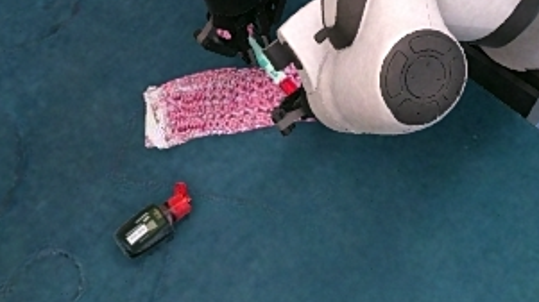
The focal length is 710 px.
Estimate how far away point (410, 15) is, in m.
0.528
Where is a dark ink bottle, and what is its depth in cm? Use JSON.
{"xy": [128, 236], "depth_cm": 89.7}
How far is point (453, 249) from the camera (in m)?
0.878
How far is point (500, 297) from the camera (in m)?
0.857
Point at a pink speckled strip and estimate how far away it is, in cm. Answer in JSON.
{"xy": [228, 95], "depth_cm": 96.1}
